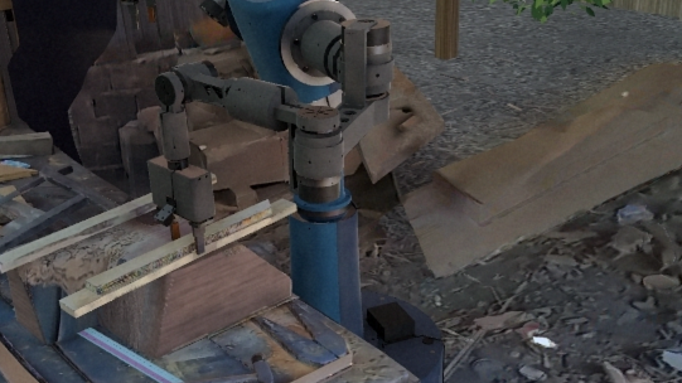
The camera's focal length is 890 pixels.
the depth at the pale wooden slat @ (x=72, y=305), in metres?
Answer: 1.45
How far back from point (x=145, y=241) is point (x=4, y=120) along the optical axis, in metres?
Answer: 1.09
Next, the distance between point (x=209, y=279) and point (x=145, y=241). Measure in metres.
Answer: 0.16
Between the pale wooden slat @ (x=72, y=305) and the thin tan slat @ (x=306, y=381), what's the distance, in metres?
Answer: 0.42
